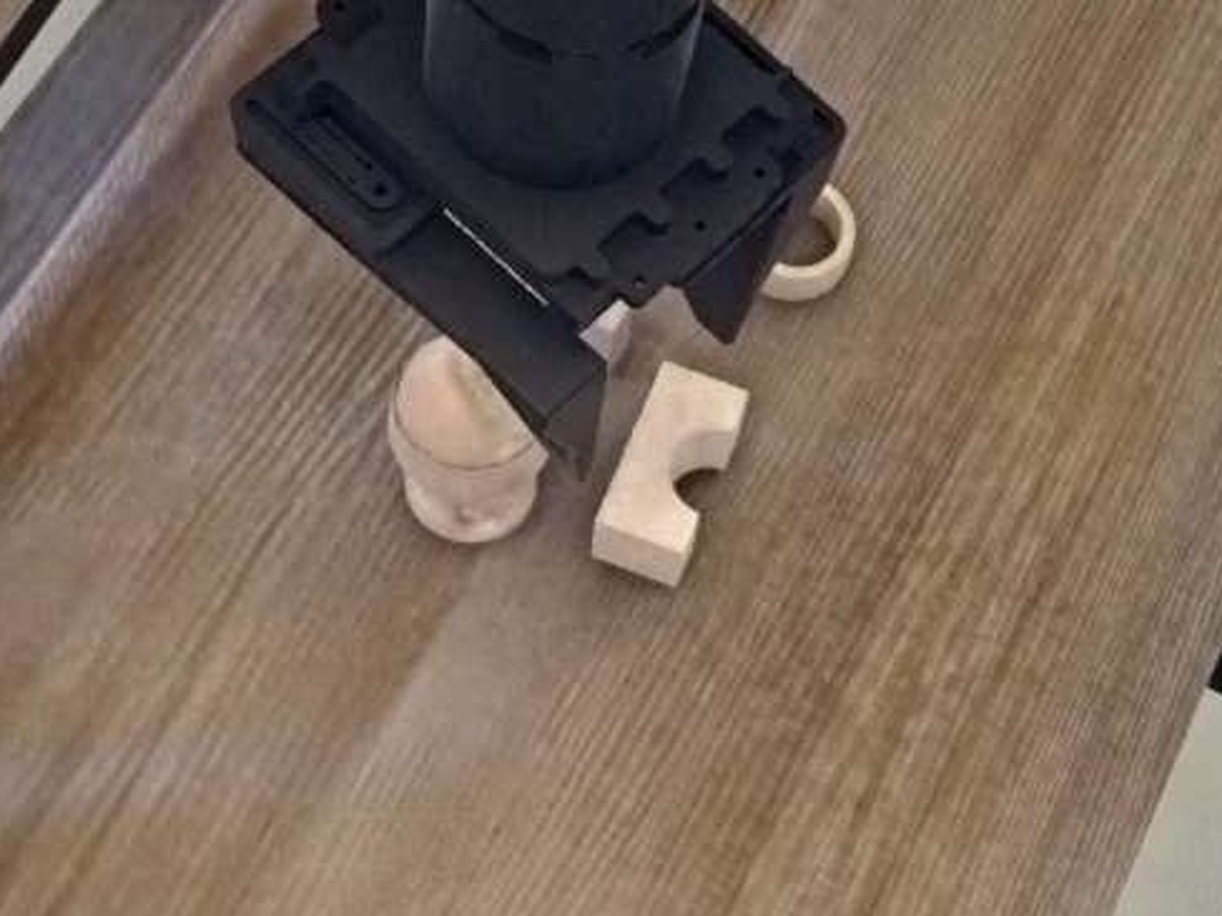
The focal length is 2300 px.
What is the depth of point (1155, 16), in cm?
85.4
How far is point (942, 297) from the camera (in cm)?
79.5
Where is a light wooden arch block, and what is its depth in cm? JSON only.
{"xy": [643, 540], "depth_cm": 71.3}
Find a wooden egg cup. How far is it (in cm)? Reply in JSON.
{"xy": [495, 503], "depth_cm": 73.0}
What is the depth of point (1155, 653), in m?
0.76
